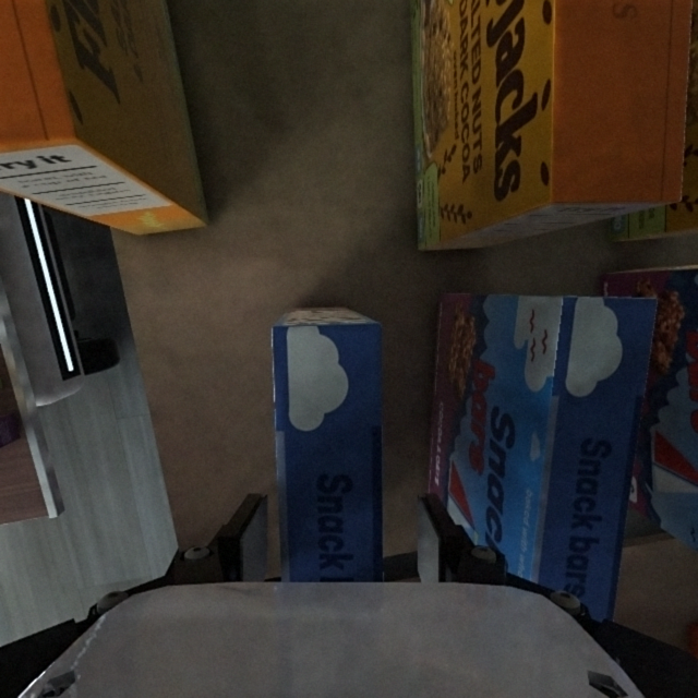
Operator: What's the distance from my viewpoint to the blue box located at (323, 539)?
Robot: Depth: 6 inches.
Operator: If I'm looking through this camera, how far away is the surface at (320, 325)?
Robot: 5 inches, roughly.
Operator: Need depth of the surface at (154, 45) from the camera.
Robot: Looks like 8 inches.
